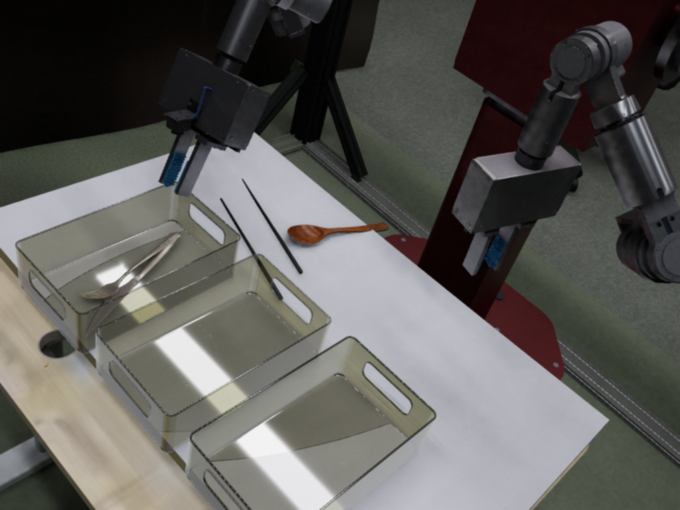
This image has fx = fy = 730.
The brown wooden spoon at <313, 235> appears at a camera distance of 1180 millimetres.
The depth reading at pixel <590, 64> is 770 millimetres.
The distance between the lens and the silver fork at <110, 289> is 998 millimetres.
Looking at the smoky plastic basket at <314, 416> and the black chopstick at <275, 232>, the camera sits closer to the smoky plastic basket.
